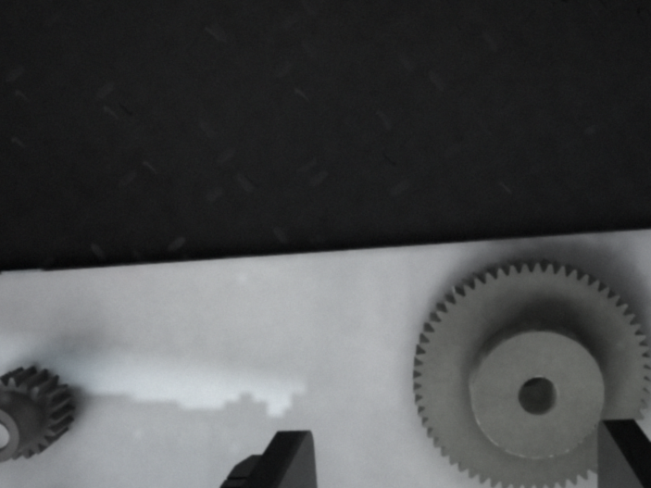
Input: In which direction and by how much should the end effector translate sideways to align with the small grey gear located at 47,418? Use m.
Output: Maybe 0.107 m left.
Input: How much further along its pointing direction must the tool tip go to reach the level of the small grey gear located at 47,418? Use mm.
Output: 34 mm or so.
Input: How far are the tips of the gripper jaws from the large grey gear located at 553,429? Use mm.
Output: About 37 mm from the large grey gear located at 553,429.
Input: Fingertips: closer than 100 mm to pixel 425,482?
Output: Yes.
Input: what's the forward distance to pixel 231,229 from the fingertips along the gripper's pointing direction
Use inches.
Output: 2.0 in more.
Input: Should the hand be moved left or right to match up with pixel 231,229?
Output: Should be left.
